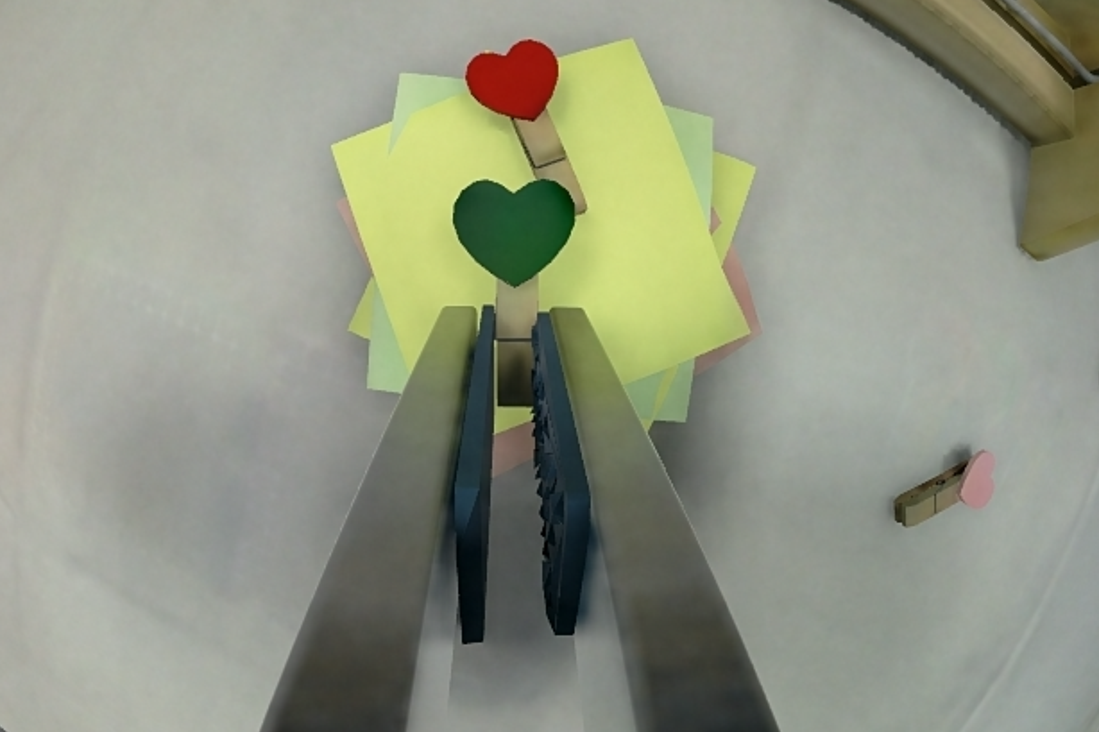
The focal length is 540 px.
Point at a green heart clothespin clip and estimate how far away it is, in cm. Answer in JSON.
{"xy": [518, 251], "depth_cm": 8.8}
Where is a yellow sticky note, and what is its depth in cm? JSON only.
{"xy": [738, 185], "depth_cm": 11.8}
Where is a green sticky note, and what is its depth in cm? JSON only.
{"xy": [700, 144], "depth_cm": 11.6}
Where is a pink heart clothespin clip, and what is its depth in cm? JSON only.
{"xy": [924, 503], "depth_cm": 12.4}
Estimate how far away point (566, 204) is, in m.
0.087
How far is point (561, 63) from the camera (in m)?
0.112
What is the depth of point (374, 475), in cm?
4.5
